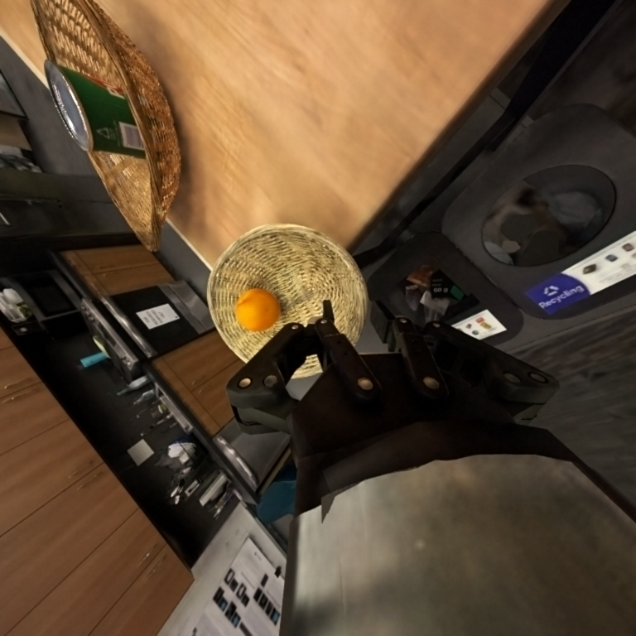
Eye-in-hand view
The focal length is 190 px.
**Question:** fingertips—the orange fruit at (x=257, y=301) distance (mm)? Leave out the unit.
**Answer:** 116

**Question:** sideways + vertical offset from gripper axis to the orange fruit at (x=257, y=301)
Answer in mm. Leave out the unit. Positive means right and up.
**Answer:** -101, -16

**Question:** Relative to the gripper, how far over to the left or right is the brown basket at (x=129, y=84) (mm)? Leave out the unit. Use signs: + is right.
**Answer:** -204

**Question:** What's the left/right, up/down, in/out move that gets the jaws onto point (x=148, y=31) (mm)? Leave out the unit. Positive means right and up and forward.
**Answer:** -211, 251, 179

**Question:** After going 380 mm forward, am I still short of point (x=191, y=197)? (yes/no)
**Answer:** no

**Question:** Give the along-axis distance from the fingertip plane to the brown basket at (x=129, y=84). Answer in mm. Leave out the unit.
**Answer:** 109

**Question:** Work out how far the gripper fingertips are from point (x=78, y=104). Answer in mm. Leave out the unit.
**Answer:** 335

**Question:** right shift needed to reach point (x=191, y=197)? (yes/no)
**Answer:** no

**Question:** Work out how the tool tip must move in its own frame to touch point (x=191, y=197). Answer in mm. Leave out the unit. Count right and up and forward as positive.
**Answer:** -213, 98, 178

